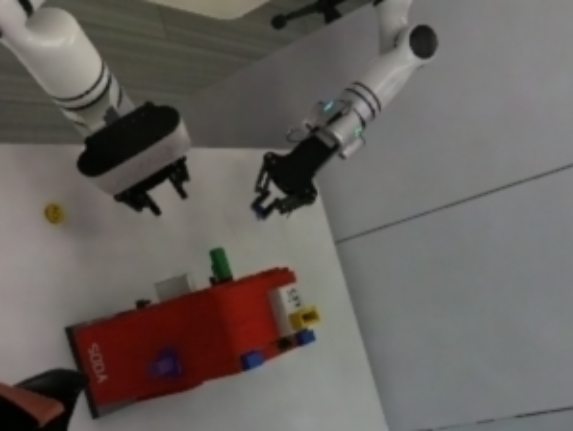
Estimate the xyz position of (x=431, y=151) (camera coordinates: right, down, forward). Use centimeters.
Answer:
(26.4, -11.4, 135.5)

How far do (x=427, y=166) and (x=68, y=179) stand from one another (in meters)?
0.674

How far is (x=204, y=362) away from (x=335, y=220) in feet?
2.439

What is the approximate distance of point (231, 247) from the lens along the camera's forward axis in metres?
1.174

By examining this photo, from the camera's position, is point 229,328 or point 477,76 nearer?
point 229,328

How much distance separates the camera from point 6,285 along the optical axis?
82.1 centimetres

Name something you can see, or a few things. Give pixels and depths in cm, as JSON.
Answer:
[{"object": "soda machine cabinet", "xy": [116, 385], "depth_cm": 82.7}]

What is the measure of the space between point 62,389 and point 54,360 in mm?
227

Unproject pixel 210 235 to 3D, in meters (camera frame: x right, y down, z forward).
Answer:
(-0.115, 0.033, 1.139)

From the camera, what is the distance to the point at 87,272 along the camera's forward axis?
3.016ft

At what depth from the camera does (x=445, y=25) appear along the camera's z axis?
4.396ft

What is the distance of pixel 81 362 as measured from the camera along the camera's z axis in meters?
0.853

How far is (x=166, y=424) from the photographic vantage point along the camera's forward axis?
0.944 metres

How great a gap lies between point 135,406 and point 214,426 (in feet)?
0.481

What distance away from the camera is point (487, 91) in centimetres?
129.8

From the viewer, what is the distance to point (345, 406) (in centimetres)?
130.8
